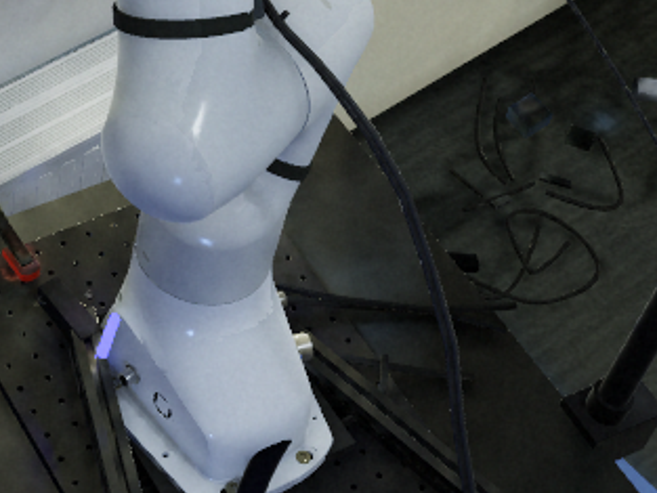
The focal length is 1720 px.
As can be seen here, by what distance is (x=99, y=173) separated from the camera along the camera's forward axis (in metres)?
1.98

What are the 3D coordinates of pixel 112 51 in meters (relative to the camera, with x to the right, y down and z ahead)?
(-0.252, -0.228, 1.992)

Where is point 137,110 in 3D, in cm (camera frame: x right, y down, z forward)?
(-12.6, -9.0, 112.6)

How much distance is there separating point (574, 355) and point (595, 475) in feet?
3.43

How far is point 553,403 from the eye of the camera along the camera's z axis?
1541mm

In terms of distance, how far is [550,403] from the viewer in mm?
1541

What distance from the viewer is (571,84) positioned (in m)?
2.89

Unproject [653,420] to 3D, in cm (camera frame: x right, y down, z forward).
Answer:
(28.1, 15.0, 154.7)

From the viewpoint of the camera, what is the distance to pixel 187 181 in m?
1.13

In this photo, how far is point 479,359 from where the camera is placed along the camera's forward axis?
1.55 metres

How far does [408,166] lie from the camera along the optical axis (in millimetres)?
2707

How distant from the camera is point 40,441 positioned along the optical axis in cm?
140.1

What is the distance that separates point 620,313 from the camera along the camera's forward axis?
8.545ft

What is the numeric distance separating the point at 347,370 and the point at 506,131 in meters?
1.39
